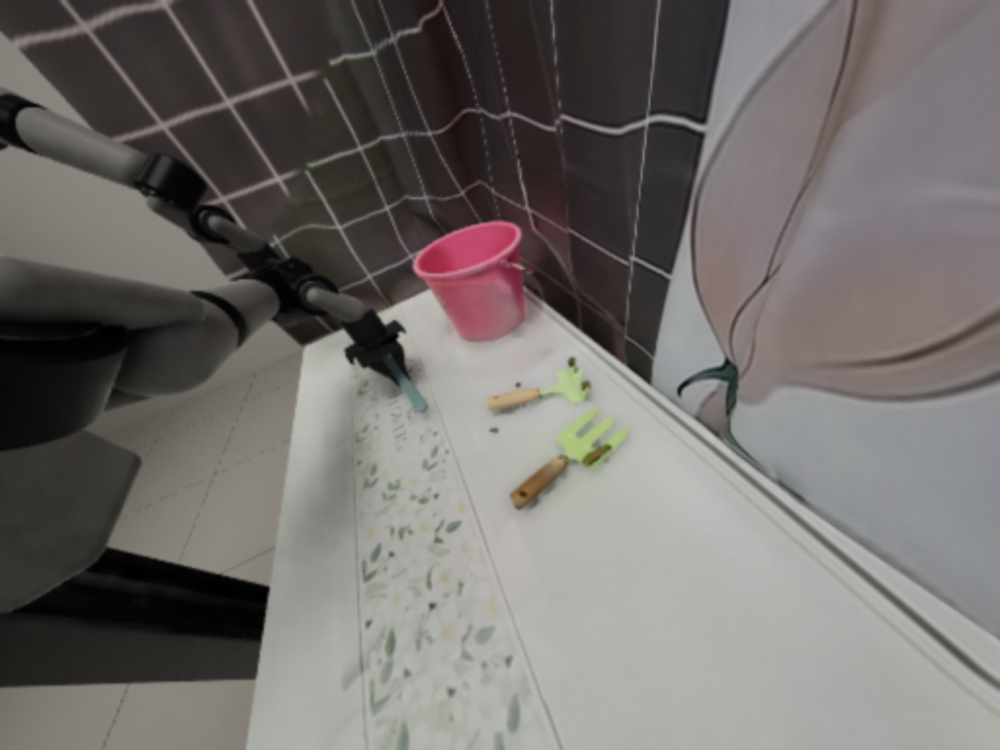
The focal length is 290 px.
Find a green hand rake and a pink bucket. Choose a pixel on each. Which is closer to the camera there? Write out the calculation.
Green hand rake: at (575, 379), depth ≈ 46.0 cm
Pink bucket: at (479, 311), depth ≈ 53.7 cm
Depths: 46.0 < 53.7
Answer: green hand rake
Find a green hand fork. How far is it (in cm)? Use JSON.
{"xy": [528, 493], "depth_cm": 34.2}
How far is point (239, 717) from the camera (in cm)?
85.8
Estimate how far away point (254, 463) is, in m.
1.58
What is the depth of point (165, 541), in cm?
136.9
